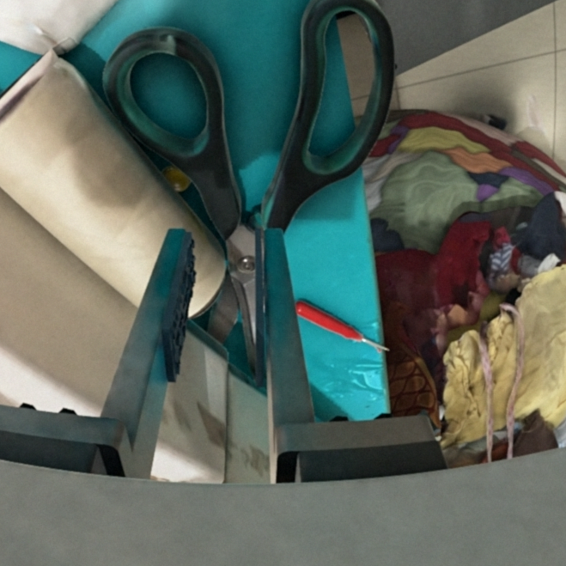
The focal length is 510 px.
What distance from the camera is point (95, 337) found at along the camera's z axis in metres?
0.206

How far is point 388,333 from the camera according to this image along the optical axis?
745 millimetres

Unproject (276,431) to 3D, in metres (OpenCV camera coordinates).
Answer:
(-0.001, 0.025, 0.084)

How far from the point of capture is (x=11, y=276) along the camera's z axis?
176 millimetres

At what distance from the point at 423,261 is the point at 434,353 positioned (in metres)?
0.174

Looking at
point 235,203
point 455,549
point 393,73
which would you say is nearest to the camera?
point 455,549

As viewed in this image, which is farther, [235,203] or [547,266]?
[547,266]

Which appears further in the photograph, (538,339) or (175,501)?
(538,339)

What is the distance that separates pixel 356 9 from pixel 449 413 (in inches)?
28.70

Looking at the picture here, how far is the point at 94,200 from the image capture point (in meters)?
0.178

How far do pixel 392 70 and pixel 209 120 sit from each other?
2.98 inches

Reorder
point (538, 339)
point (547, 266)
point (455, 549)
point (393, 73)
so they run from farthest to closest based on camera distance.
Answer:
1. point (547, 266)
2. point (538, 339)
3. point (393, 73)
4. point (455, 549)

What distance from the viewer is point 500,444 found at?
806 millimetres

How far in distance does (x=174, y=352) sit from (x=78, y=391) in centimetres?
8.3

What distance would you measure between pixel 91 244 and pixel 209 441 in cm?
11.7

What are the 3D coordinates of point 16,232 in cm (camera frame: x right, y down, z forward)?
(-10.8, -1.7, 18.7)

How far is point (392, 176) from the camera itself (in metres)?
0.970

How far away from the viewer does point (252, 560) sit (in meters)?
0.058

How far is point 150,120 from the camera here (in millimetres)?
201

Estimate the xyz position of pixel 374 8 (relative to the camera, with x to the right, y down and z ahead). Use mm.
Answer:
(35, -98, 162)

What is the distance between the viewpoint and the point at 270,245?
6.10 inches

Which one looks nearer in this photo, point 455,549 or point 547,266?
point 455,549

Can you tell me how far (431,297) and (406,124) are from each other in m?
0.470
